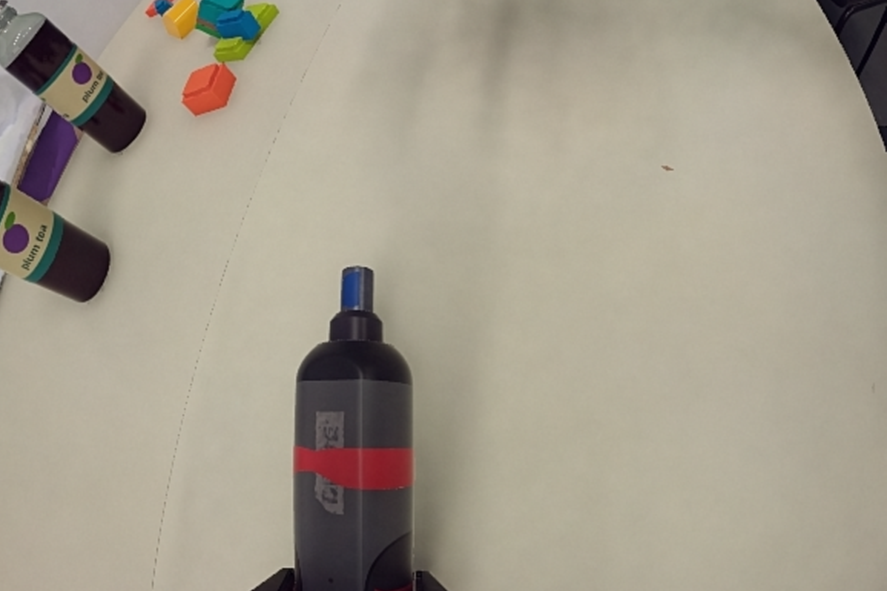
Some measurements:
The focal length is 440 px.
The toy block seen at (257,20) sits 15.4 in from the gripper's fingertips.
The along-axis distance from the fingertips to the bottle seen at (39,49) works out to 6.5 in.
To reach the orange block seen at (211,91), the hand has to go left.
